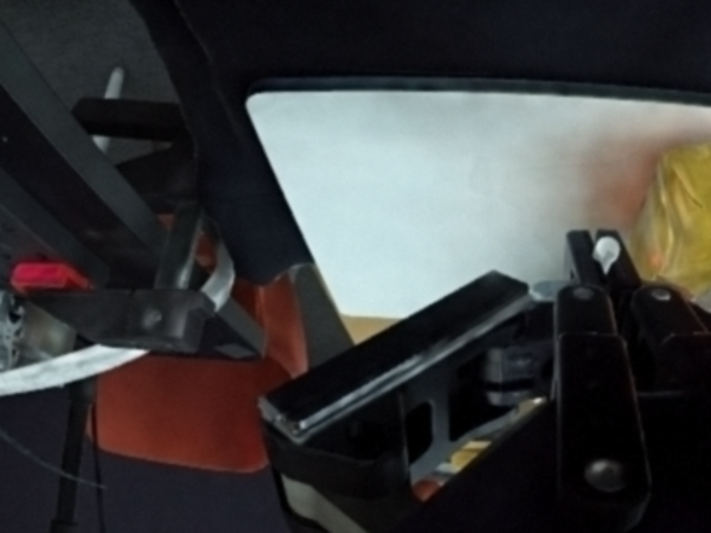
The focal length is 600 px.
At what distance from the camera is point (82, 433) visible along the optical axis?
0.41 meters

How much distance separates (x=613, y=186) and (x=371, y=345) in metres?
0.15

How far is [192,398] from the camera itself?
1.31 meters

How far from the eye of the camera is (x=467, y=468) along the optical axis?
0.08 m

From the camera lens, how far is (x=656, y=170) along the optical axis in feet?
0.62

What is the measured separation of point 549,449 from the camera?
0.268 feet

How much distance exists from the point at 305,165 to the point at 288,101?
0.119 feet

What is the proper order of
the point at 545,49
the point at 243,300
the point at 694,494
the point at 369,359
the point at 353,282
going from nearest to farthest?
the point at 694,494, the point at 369,359, the point at 545,49, the point at 353,282, the point at 243,300

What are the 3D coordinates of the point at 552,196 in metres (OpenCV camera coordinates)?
(0.075, -0.027, 0.217)

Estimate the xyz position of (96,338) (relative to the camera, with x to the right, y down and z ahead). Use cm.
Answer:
(-11.3, 3.1, 24.3)

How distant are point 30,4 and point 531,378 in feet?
4.32

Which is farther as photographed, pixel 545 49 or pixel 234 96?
pixel 234 96

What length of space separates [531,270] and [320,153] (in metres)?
0.13

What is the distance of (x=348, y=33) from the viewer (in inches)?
6.36

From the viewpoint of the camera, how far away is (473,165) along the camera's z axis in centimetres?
20.5

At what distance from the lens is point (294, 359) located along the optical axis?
97.6 cm

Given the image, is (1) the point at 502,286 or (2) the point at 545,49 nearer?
(1) the point at 502,286

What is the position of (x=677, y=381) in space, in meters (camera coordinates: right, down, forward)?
(0.054, 0.020, 0.090)

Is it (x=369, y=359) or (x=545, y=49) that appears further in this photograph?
(x=545, y=49)

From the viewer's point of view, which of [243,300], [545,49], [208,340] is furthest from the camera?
[243,300]

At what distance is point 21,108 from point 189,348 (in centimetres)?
11.4

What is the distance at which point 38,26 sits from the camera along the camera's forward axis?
111.4cm

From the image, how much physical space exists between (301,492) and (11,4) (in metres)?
1.35
